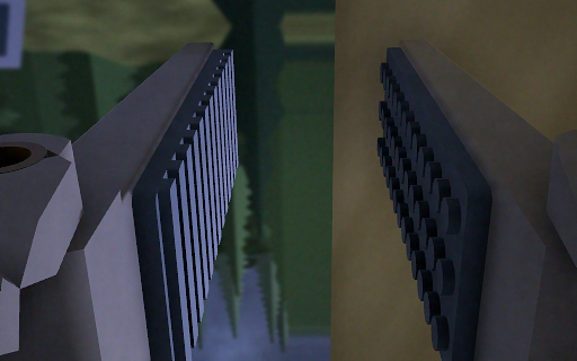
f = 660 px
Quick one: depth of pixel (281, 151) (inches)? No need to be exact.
The depth is 4 in.
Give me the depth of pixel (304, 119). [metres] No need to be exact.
0.11 m, roughly.
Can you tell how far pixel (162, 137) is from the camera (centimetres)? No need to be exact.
I'd say 6 cm.
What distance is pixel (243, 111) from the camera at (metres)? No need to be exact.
Approximately 0.11 m.
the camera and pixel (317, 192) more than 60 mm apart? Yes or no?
Yes.
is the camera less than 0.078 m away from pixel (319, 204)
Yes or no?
No.
